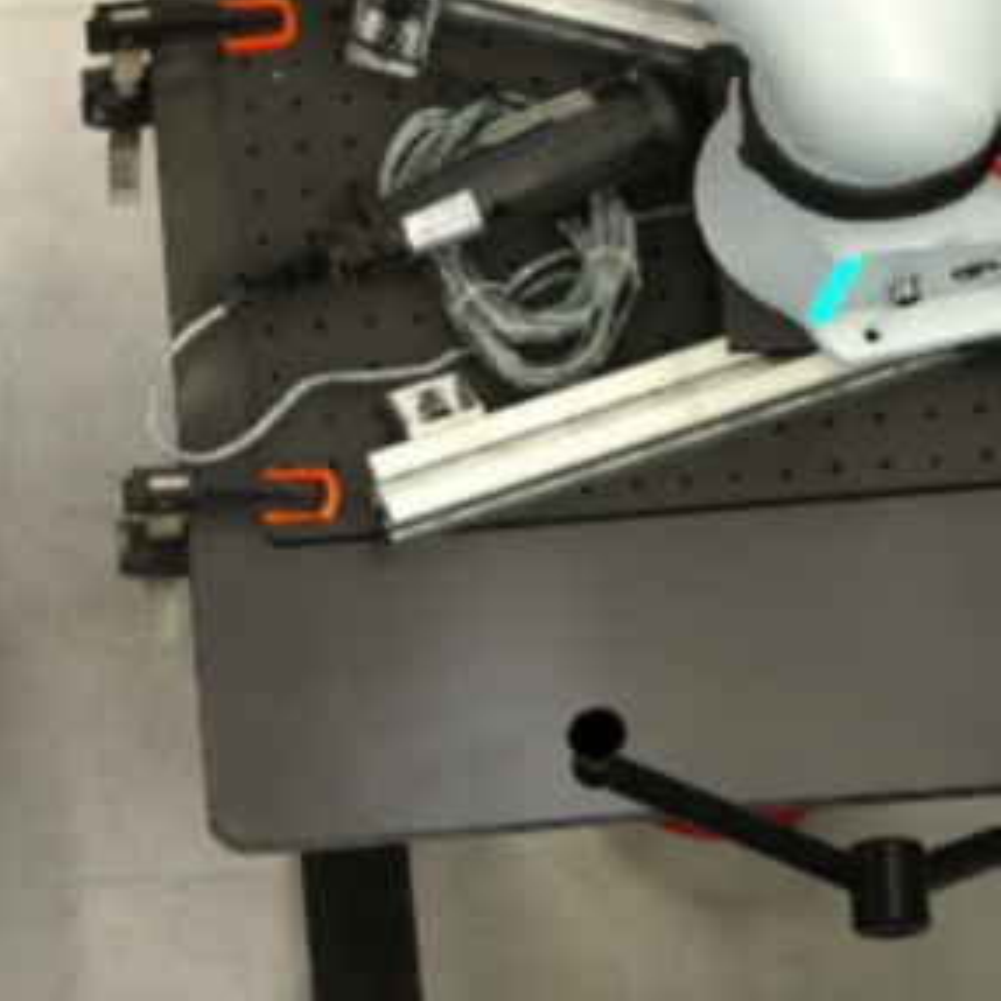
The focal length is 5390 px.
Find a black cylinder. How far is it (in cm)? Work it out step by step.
Pixel: (551, 138)
Edges: (214, 286), (671, 107)
Size in pixels = sqrt((671 - 214)**2 + (286 - 107)**2) = 491 px
Actual size ~ 24.9 cm
Distance from the camera = focal length * actual size / size in pixels = 5390 * 24.9 / 491 = 273.3 cm
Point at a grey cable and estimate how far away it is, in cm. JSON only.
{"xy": [488, 323], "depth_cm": 275.1}
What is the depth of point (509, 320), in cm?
273.7
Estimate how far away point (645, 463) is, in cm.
272.8
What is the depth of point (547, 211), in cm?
278.7
